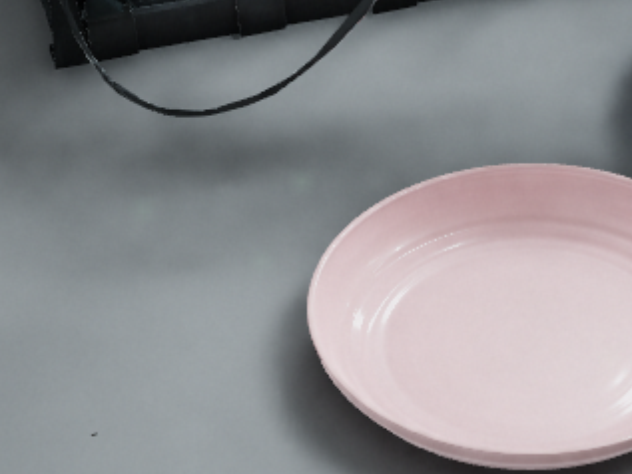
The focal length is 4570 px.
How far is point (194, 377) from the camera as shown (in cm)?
205.3

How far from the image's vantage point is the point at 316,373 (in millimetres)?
2053

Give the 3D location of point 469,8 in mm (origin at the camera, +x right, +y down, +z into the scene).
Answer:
(76, -113, 2257)

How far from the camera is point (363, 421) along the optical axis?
202.7cm

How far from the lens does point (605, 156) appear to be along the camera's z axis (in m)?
2.164

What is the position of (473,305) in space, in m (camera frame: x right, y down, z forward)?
(0.072, 0.031, 2.075)

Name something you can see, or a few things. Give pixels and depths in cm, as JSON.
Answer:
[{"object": "pink plate", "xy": [571, 353], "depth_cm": 204.8}]

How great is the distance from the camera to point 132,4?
2.236 m

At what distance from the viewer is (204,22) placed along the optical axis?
2.237 m

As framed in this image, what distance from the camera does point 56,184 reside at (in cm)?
216.2

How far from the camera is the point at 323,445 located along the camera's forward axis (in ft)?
6.614
